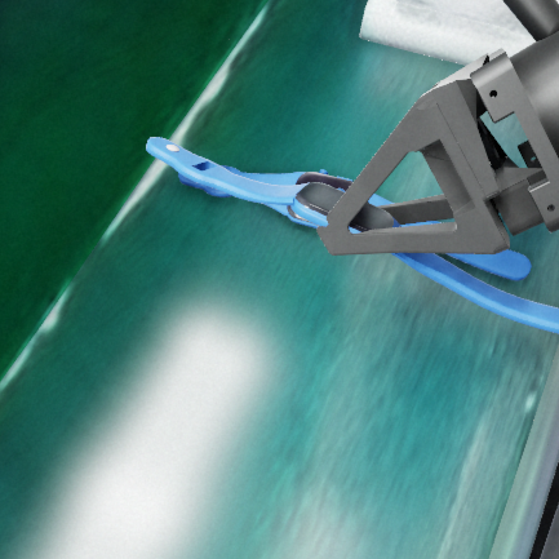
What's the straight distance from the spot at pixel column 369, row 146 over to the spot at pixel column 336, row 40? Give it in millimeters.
Approximately 109 mm
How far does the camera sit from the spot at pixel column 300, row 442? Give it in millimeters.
Approximately 356 mm
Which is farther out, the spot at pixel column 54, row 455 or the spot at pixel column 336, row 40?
The spot at pixel column 336, row 40
